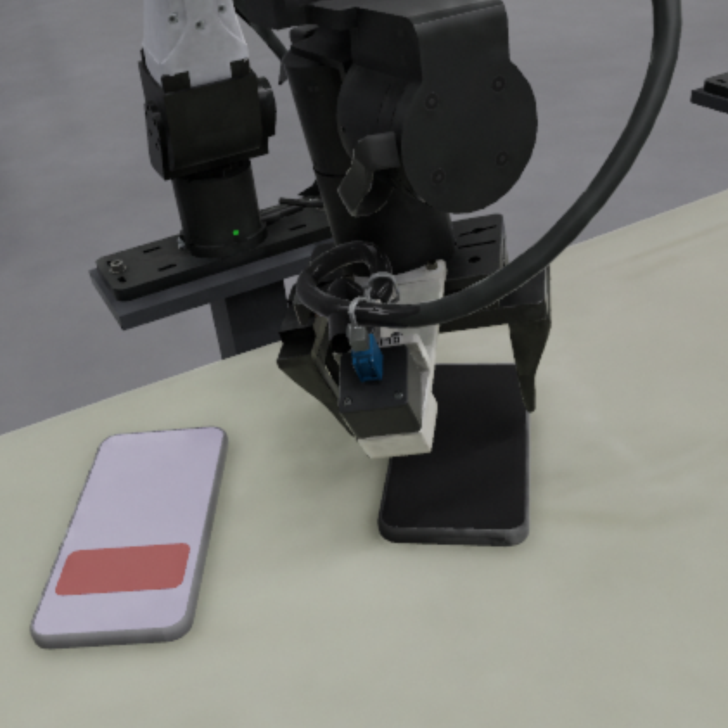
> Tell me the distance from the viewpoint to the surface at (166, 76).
632 millimetres.
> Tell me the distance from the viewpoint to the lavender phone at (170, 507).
496 millimetres.
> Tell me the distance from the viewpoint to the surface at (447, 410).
546 millimetres.
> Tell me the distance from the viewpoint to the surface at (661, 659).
392 millimetres.
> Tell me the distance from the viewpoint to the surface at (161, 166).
691 millimetres.
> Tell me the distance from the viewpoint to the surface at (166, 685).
403 millimetres.
